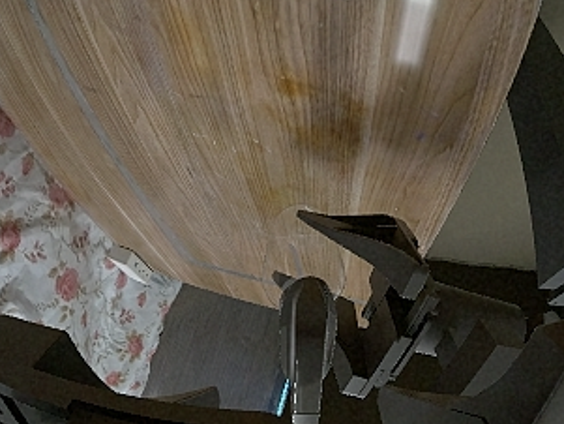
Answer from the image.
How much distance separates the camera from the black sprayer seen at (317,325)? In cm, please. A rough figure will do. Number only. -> 16
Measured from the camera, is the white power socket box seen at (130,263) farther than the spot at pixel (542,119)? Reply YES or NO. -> YES
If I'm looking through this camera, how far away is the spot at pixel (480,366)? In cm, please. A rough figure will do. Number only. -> 14
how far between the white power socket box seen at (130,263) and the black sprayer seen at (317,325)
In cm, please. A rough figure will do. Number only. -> 83
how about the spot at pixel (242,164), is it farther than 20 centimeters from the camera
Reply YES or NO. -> YES
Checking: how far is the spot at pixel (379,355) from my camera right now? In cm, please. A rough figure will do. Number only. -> 21
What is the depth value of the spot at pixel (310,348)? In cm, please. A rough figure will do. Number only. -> 16
